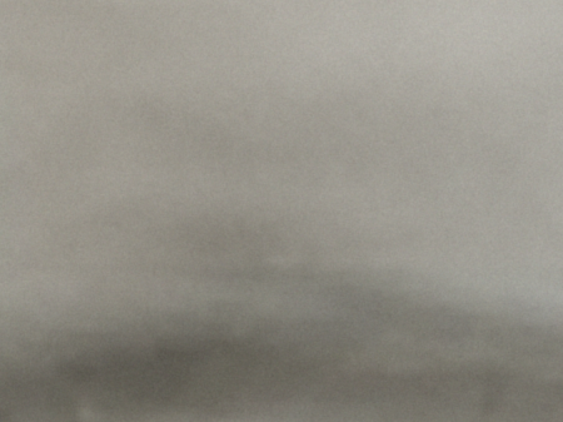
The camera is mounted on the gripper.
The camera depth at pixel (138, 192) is 2 in.
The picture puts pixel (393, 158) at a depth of 2 in.
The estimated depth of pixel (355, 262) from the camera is 2 in.
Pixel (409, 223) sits 2 in from the camera.
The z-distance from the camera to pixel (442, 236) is 2 in.
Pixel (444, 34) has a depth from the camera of 2 in.
